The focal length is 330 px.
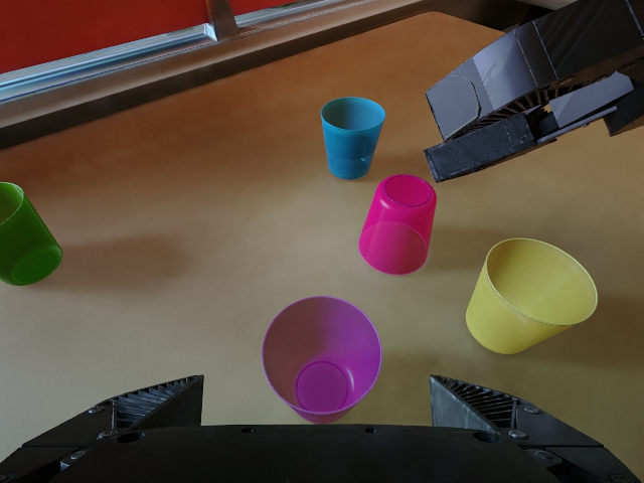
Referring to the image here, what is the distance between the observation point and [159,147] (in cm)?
50.2

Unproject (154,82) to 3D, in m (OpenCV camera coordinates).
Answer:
(-0.302, -0.287, 0.600)

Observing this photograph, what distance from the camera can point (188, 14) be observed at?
59.2 cm

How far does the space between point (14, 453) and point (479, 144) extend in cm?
27.5

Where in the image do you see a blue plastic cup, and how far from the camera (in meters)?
[359,116], 0.441 meters

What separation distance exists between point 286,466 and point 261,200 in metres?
0.391

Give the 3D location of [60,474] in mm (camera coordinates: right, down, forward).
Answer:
(-40, 35, 51)

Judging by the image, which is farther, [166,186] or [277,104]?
[277,104]

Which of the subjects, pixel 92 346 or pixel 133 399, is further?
pixel 92 346

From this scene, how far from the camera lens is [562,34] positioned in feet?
0.408

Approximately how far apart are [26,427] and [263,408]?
0.607 ft

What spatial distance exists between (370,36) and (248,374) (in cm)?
79.7

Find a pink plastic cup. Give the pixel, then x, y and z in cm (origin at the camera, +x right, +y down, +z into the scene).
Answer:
(391, 250), at (6.9, 0.8, 33.0)

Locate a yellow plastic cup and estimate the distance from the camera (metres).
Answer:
(535, 307), 0.302 metres

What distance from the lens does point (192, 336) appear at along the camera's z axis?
31.0cm

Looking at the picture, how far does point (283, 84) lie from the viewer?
632 millimetres

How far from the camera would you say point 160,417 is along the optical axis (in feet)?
0.379

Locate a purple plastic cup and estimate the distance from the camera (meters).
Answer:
(323, 366), 0.291 meters

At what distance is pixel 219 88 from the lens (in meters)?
0.622

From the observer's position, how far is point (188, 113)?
56.5cm

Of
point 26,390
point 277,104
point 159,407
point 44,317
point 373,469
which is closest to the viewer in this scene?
point 373,469
